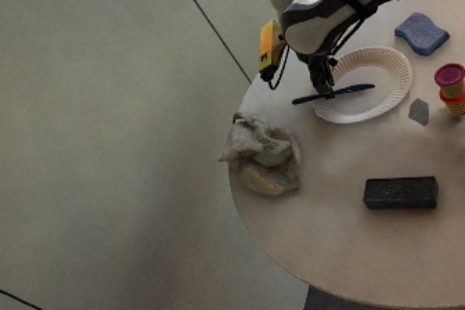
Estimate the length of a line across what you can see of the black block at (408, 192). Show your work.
Real size ≈ 12.9 cm
Endpoints: (364, 195), (438, 191)
Size in the image = √((438 - 364)² + (195 - 191)²) = 74 px
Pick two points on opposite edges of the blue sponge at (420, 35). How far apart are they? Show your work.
Real size ≈ 7.6 cm
Endpoints: (410, 47), (433, 21)
Size in the image = √((433 - 410)² + (47 - 21)²) = 35 px
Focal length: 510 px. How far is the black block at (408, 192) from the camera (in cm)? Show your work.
Depth = focal length · real size / size in the image = 510 · 12.9 / 74 = 88.9 cm
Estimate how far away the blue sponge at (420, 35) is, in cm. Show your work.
Depth = focal length · real size / size in the image = 510 · 7.6 / 35 = 110.7 cm
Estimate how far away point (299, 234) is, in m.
1.020
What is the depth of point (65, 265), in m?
1.146
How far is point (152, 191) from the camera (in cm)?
138.2
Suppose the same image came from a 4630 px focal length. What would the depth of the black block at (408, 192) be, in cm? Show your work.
Depth = focal length · real size / size in the image = 4630 · 12.9 / 74 = 807.1 cm
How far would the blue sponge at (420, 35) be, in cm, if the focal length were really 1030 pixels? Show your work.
Depth = focal length · real size / size in the image = 1030 · 7.6 / 35 = 223.7 cm
